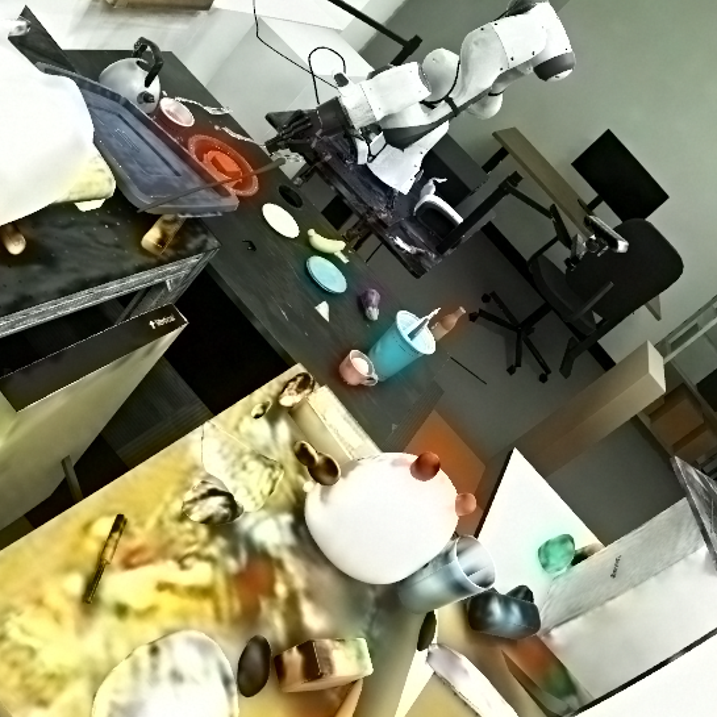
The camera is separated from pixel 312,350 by 129.9 centimeters.
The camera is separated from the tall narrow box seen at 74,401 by 105.0 centimeters.
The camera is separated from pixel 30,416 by 92.9 centimeters.
